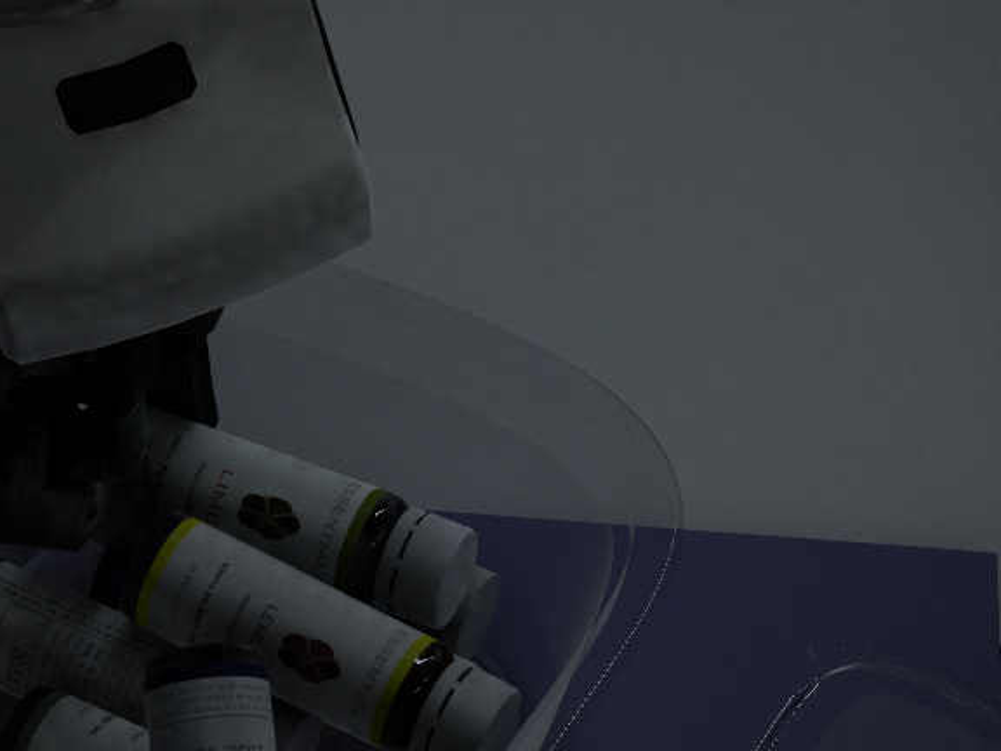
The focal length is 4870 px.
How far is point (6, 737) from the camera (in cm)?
93.8
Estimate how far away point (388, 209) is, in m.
1.083
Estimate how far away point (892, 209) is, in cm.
109.0
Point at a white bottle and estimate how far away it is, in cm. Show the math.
Pixel: (377, 673)
Edges: (135, 556), (423, 702)
Span in pixels = sqrt((423 - 135)^2 + (702 - 556)^2) = 323 px
Real span ≈ 6.4 cm
Distance = focal length * real span / span in pixels = 4870 * 6.4 / 323 = 96.5 cm
